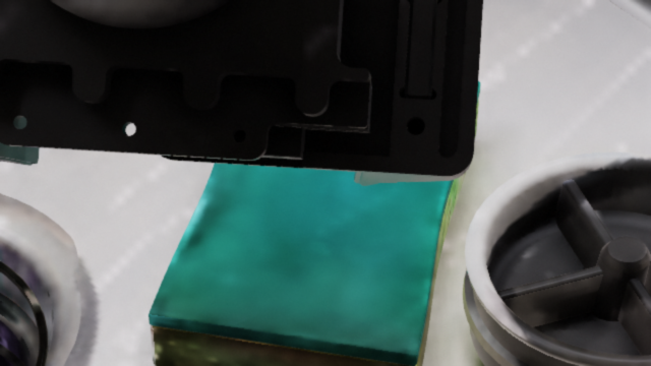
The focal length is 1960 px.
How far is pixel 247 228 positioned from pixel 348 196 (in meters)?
0.029

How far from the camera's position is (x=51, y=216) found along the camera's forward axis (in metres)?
0.554

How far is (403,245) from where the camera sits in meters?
0.508

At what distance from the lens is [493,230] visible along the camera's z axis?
511mm

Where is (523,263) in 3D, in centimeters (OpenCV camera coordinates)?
(5.2, 2.1, 51.9)

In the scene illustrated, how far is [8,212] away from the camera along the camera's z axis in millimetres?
554

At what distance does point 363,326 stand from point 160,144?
0.144 meters

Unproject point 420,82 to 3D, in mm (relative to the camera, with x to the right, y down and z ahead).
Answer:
(18, -19, 363)

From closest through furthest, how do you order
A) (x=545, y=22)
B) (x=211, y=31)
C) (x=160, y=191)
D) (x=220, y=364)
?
1. (x=211, y=31)
2. (x=220, y=364)
3. (x=160, y=191)
4. (x=545, y=22)

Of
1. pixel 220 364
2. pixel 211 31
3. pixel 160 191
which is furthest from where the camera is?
pixel 160 191

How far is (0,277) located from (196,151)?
0.720 feet

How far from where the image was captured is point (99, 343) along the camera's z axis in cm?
51.8

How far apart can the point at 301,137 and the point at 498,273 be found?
0.168m

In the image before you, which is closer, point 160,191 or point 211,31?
point 211,31

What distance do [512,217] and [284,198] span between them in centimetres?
6.1

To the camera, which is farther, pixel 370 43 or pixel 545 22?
pixel 545 22

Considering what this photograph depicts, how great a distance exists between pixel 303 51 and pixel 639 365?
0.530 feet

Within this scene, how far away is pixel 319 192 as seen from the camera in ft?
1.715

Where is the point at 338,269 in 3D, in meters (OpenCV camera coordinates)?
(0.003, 0.022, 0.501)

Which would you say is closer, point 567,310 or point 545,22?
point 567,310

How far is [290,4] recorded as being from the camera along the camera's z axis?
34.7 centimetres

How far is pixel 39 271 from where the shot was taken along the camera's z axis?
0.541 m

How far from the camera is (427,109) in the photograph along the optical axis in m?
0.362
